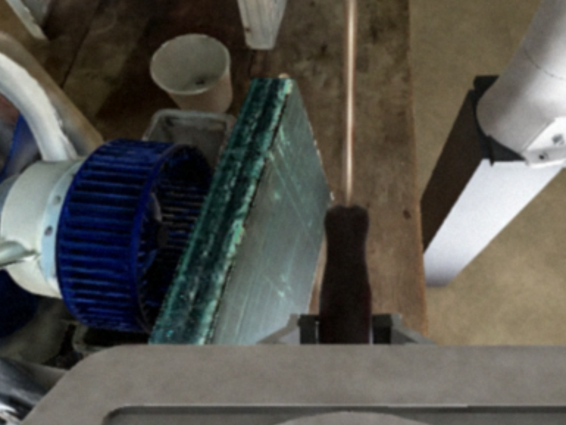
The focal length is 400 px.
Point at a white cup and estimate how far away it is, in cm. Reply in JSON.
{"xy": [188, 63], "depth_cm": 65.1}
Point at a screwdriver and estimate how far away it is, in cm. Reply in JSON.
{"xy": [349, 271], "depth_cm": 18.4}
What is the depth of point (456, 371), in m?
0.140
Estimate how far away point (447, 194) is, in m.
0.815
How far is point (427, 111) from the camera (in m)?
1.657
